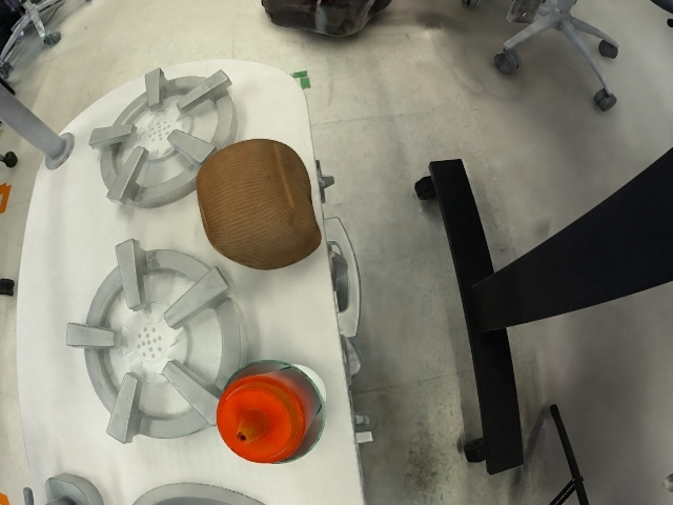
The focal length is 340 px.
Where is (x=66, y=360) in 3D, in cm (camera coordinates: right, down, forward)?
(-21.8, 8.7, 20.7)

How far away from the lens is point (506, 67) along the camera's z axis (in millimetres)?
794

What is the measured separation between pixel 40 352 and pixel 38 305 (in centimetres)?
4.2

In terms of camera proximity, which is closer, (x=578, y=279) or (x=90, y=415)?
(x=90, y=415)

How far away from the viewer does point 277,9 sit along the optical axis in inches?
32.73

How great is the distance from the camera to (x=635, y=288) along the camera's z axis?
0.19 meters

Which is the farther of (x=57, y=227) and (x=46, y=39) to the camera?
(x=46, y=39)

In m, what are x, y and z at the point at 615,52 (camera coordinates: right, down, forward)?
(1.033, -0.741, 0.813)

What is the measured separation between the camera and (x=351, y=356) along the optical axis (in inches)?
9.78

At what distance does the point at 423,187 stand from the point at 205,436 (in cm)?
59.8

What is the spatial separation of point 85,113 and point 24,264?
17.2 centimetres

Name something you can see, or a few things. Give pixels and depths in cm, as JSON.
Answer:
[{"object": "office chair", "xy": [507, 62], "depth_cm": 77.7}]

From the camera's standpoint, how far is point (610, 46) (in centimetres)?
80.6

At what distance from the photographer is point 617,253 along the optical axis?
21.2 centimetres

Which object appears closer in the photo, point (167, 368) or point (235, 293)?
point (167, 368)

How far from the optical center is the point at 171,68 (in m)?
0.29

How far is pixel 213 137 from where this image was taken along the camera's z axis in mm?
243

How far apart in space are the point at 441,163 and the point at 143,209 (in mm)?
556
